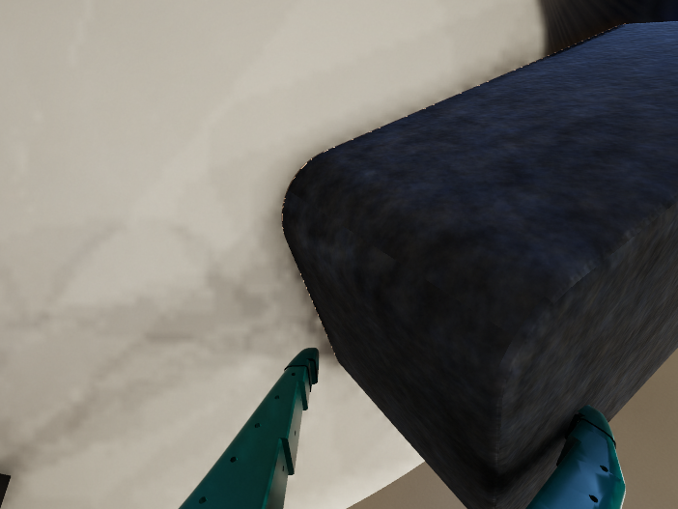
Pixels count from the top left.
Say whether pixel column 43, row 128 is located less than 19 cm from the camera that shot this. yep
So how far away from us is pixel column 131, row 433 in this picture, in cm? Maybe 13.4 cm.
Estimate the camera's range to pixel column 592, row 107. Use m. About 0.100 m from the camera.
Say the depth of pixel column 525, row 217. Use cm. Roughly 6.7 cm.
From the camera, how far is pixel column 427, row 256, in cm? Looks like 7.0 cm.
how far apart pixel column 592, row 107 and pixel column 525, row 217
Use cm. approx 6.8 cm
